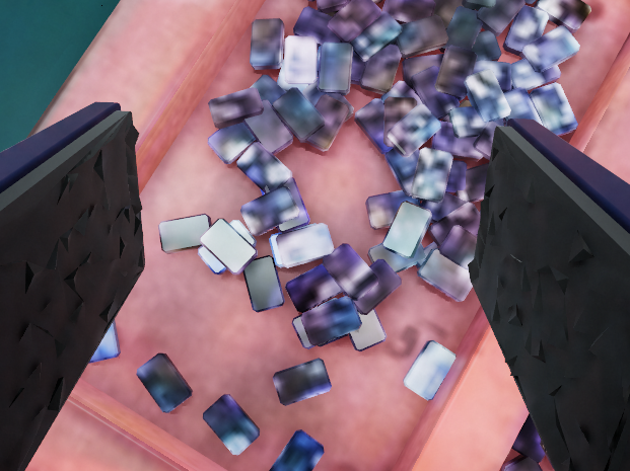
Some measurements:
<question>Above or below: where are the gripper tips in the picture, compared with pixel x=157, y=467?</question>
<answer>Above.</answer>
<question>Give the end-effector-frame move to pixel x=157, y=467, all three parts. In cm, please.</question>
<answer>Left by 3.5 centimeters, down by 7.3 centimeters, forward by 1.8 centimeters.</answer>
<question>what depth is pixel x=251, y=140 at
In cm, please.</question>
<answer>16.0 centimeters.</answer>
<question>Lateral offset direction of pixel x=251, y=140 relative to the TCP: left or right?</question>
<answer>Left.</answer>
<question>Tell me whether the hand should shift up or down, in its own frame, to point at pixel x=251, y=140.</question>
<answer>Down.</answer>
